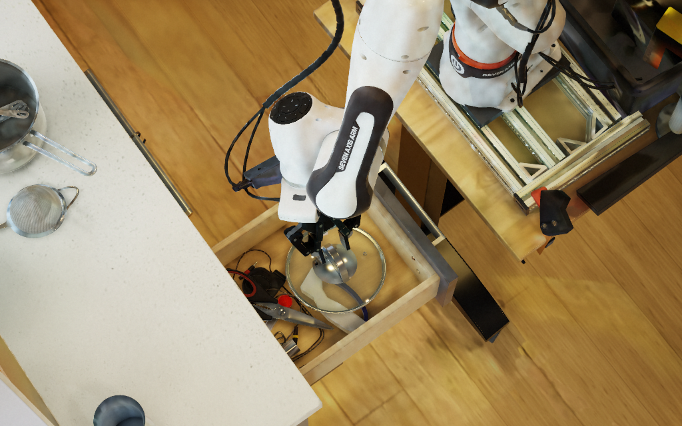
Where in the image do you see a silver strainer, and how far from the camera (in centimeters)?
[34,218], 228.7 centimeters

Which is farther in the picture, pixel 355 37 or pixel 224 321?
pixel 224 321

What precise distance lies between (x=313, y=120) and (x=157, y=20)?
143.1cm

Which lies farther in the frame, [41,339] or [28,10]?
[28,10]

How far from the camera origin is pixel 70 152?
7.392 feet

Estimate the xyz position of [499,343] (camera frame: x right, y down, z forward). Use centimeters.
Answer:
(35.5, 29.4, 320.5)

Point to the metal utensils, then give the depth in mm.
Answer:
(4, 112), 2378 mm

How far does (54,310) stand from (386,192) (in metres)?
0.58

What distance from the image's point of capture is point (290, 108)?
7.042 ft

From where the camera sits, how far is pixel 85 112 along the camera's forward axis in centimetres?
239.6

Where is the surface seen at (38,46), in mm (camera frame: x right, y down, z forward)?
(-516, -285, 2436)

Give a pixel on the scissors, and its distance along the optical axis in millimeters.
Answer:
[261, 292], 2425 millimeters

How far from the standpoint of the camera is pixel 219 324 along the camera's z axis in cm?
227.5

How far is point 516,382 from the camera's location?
10.419 ft

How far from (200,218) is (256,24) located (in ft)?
1.68

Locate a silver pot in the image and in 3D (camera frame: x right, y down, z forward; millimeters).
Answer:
(16, 144), at (-514, -109, 2262)

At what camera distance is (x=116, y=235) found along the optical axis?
2324 mm

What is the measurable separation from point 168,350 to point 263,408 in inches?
7.03

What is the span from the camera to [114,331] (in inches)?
89.42

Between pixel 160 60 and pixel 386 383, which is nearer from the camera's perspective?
pixel 386 383

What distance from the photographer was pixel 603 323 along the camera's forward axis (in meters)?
3.22
